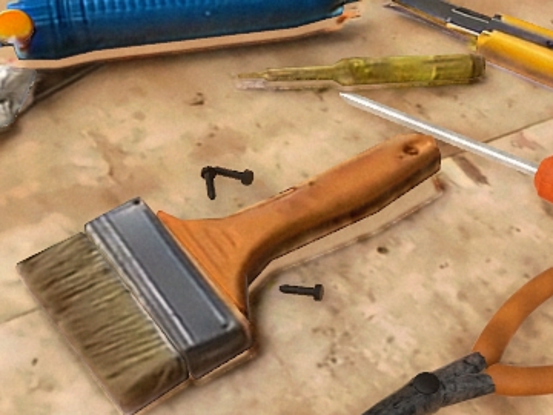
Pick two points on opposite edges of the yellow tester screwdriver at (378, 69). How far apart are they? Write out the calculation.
Physical size ≈ 13.3 cm
Edge pixels: (238, 75), (485, 66)
Size in the image = √((485 - 238)² + (75 - 66)²) = 247 px
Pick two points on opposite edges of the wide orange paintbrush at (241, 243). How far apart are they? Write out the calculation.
Physical size ≈ 19.2 cm
Edge pixels: (69, 343), (429, 135)
Size in the image = √((429 - 69)² + (343 - 135)²) = 416 px
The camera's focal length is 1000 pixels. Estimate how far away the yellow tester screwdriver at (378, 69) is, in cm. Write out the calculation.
Distance = focal length × physical size / size in the image = 1000 × 13.3 / 247 = 53.8 cm
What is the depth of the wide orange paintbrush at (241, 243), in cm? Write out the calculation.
Distance = focal length × physical size / size in the image = 1000 × 19.2 / 416 = 46.2 cm
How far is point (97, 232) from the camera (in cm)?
43.7
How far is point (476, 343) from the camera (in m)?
0.417
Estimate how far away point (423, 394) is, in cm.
39.4
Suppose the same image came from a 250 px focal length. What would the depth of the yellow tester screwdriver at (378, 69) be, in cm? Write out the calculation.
Distance = focal length × physical size / size in the image = 250 × 13.3 / 247 = 13.5 cm
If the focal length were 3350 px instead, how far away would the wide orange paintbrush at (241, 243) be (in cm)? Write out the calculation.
Distance = focal length × physical size / size in the image = 3350 × 19.2 / 416 = 154.6 cm
